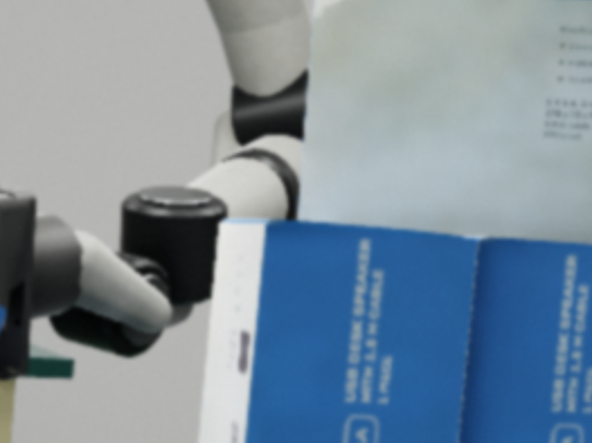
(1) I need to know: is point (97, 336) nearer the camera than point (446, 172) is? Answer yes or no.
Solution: No.
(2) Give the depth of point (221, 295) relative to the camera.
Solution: Approximately 81.8 cm.
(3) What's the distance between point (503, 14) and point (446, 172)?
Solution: Just about 7.2 cm.
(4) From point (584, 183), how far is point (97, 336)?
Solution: ~37.3 cm
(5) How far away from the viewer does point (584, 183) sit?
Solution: Roughly 79.1 cm from the viewpoint.
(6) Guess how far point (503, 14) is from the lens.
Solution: That's 80.0 cm.
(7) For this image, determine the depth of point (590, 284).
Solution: Maybe 73.1 cm.
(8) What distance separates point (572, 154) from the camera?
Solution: It's about 79.2 cm away.
